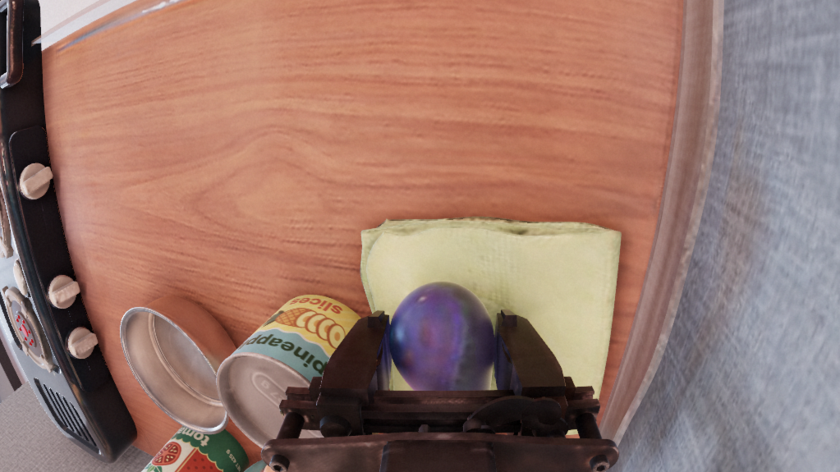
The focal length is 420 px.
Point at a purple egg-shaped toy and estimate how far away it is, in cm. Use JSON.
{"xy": [451, 356], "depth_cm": 14.3}
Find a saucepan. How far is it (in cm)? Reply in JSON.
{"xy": [176, 370], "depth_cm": 26.2}
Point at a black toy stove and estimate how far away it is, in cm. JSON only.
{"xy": [42, 345], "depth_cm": 23.8}
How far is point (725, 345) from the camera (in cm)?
11.1
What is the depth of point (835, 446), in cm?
5.3
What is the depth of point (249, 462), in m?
0.293
